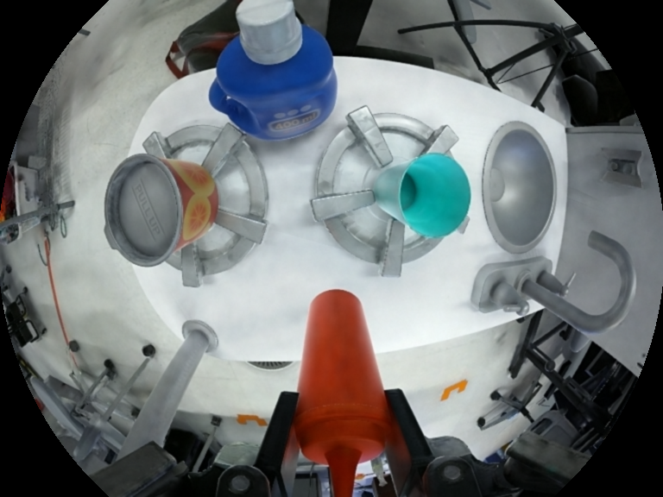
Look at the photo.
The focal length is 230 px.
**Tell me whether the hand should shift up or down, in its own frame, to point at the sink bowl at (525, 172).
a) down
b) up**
b

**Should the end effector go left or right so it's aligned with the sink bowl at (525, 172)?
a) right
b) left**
a

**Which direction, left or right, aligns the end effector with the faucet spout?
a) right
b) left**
a

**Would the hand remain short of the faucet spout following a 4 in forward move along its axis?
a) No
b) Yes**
a

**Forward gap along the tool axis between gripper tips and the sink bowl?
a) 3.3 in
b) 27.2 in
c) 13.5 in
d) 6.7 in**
d

